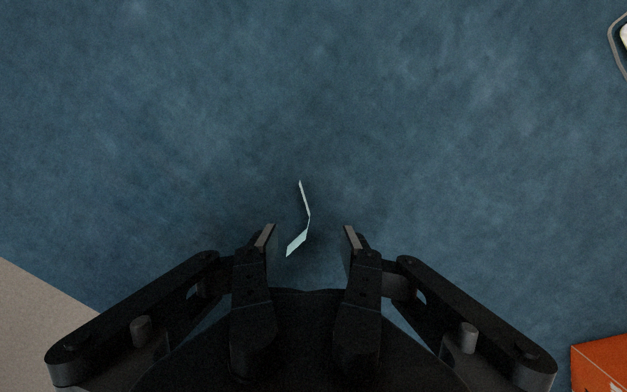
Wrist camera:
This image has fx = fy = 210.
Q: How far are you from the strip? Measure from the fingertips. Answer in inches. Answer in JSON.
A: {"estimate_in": 1.8}
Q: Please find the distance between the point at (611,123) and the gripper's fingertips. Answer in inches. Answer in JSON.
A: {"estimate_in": 10.8}
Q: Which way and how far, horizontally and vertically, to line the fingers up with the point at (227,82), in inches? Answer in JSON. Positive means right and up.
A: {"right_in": -2.6, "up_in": 4.5}
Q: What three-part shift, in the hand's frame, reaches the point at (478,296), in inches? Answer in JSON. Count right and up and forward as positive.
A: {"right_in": 7.0, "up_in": -3.6, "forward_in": 2.0}
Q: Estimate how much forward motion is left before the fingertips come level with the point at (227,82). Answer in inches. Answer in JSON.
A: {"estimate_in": 2.0}
